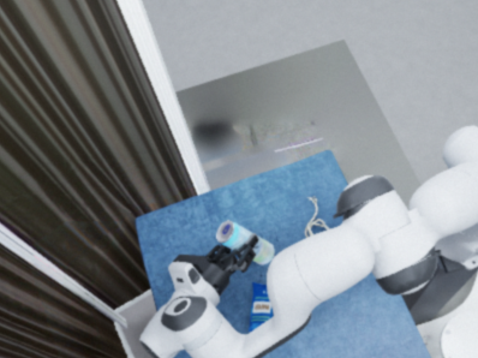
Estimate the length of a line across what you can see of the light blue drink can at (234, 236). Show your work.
True size ≈ 7.1 cm
Edges: (218, 227), (244, 242)
Apparent size = √((244 - 218)² + (242 - 227)²) = 30 px
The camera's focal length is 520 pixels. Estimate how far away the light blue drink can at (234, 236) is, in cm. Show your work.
Distance from the camera = focal length · true size / apparent size = 520 · 7.1 / 30 = 123.1 cm
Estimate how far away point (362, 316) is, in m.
1.32
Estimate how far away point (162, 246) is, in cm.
144.9
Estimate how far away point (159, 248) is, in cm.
144.8
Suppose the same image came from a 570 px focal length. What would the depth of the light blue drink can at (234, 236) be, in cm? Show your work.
Distance from the camera = focal length · true size / apparent size = 570 · 7.1 / 30 = 134.9 cm
